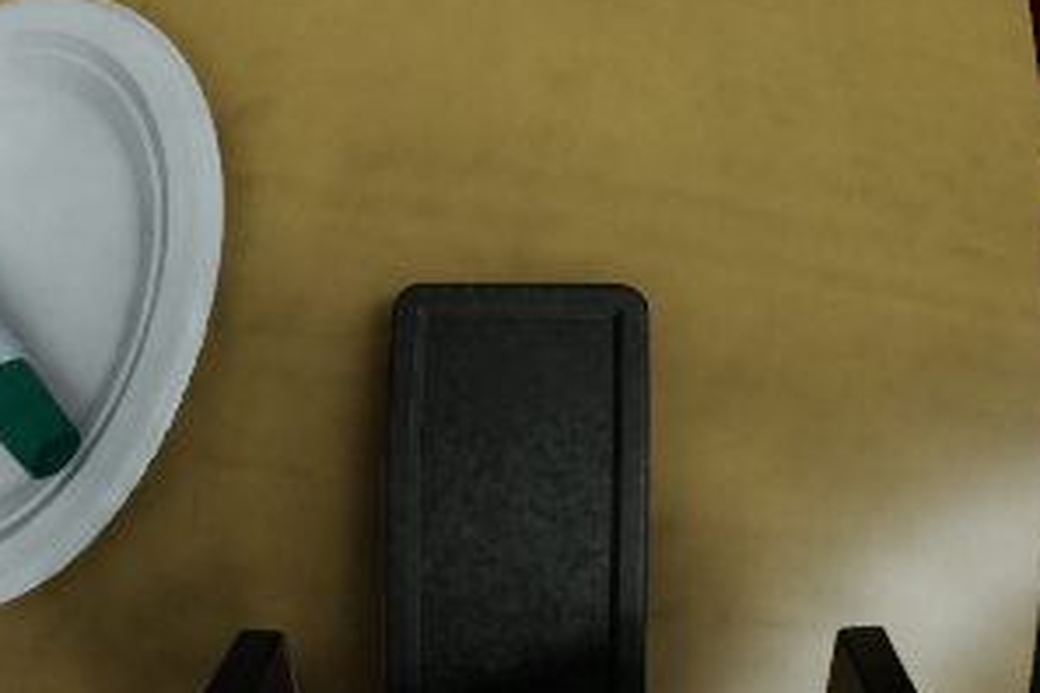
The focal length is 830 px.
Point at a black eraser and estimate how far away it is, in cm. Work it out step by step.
Location: (502, 474)
Endpoints: (381, 603), (646, 603)
Size in the image = 646 - 381 = 265 px
Physical size: about 5.0 cm
Depth = focal length * physical size / size in the image = 830 * 5.0 / 265 = 15.7 cm
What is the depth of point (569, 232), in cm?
18.7
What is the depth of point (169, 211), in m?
0.172
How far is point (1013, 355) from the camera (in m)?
0.186
